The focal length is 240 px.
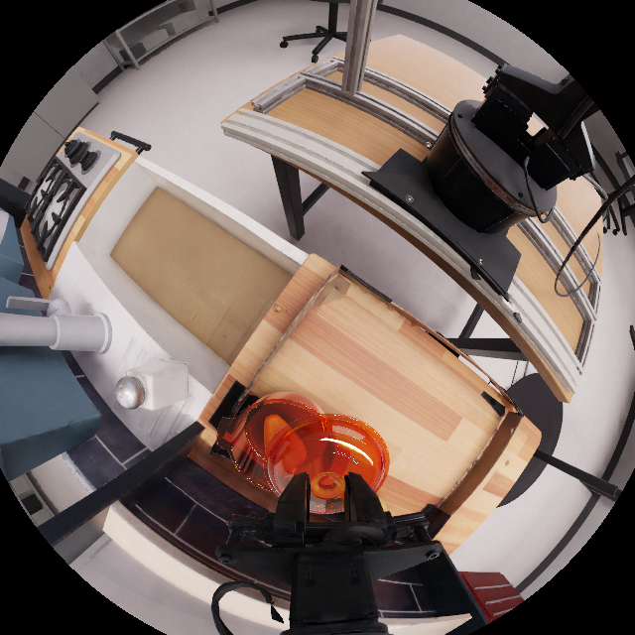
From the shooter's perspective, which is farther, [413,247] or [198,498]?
[413,247]

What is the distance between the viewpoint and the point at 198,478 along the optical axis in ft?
0.59

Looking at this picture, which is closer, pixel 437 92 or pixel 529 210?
pixel 529 210

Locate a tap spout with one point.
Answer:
[45, 332]

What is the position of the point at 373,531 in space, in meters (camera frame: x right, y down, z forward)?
(0.024, 0.093, 0.075)

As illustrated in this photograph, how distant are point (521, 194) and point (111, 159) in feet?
1.61

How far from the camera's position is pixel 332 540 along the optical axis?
0.239 feet

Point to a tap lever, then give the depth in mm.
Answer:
(50,307), 142 mm

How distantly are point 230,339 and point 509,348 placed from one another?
0.52 m

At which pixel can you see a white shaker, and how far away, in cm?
(130, 394), 12.7 cm

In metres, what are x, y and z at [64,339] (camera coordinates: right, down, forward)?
(-0.241, 0.021, 0.139)

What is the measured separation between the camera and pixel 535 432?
0.662ft

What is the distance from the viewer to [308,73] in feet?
0.73

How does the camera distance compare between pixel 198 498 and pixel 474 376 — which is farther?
pixel 474 376

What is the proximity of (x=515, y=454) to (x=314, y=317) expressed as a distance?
311 millimetres

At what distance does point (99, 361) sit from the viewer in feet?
0.66

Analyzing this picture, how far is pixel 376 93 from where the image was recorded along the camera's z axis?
0.800 ft

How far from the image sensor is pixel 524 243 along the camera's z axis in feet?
0.75

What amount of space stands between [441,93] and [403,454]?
53.7cm

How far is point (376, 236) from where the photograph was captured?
76.1 cm
